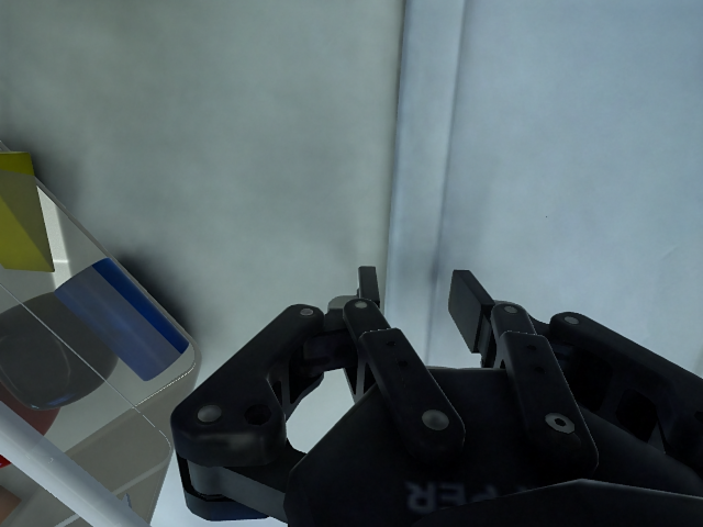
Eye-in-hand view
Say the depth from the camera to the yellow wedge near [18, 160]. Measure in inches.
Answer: about 6.8 inches
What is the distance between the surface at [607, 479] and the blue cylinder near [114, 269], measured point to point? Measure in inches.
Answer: about 8.2 inches
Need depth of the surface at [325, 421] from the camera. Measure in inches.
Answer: about 9.3 inches
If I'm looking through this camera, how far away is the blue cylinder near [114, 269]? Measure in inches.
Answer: about 7.3 inches
